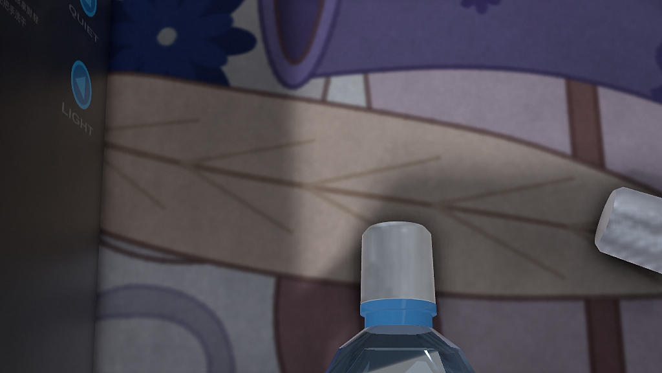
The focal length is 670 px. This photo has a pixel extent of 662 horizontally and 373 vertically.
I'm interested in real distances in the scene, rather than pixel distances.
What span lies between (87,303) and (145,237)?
0.02m

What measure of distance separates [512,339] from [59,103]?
0.10 m

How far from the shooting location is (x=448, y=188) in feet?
0.45

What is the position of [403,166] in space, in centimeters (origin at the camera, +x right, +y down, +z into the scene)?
(1.5, -0.4, 14.0)

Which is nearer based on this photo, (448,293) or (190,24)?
(448,293)

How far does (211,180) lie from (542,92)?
0.07 metres

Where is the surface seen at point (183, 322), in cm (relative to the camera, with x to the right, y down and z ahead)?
(-2.9, 2.7, 13.4)

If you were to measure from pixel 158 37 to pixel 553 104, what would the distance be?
0.291 ft

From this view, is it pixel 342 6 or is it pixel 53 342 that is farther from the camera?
pixel 342 6

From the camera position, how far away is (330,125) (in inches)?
5.66

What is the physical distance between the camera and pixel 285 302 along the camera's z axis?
0.13 m

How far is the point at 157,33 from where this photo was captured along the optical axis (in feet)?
0.50

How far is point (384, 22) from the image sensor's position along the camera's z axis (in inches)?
5.90

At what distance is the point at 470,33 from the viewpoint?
0.484 feet

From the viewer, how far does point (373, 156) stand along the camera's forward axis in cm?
14.1

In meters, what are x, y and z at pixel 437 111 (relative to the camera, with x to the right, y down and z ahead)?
(0.023, -0.016, 0.143)

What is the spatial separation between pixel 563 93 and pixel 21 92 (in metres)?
0.11

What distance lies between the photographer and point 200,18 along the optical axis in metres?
0.15

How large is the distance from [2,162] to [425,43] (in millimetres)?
89

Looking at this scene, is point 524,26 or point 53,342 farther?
point 524,26

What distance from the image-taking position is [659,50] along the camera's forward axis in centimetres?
14.4
